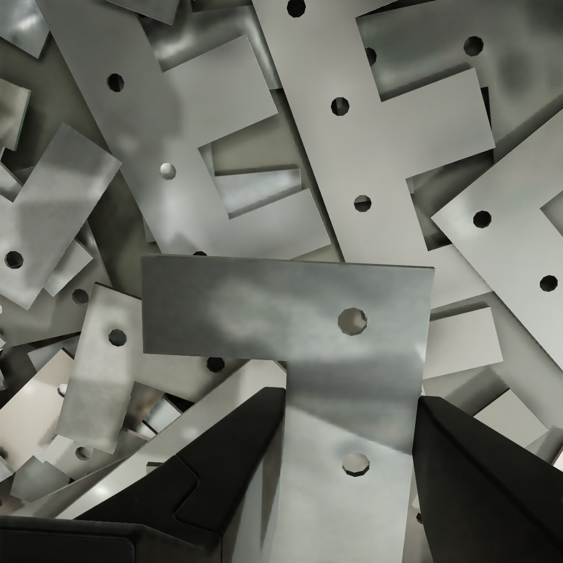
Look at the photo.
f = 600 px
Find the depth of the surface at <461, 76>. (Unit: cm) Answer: Somewhere near 15.7 centimetres.
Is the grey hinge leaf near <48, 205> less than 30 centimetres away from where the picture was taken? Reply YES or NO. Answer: YES
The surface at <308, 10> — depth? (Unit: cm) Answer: Approximately 15.5 centimetres.
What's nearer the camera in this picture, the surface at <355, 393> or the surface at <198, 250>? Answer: The surface at <355, 393> sits closer.
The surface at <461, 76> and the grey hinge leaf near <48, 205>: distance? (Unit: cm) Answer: Best guess: 11.3 centimetres.
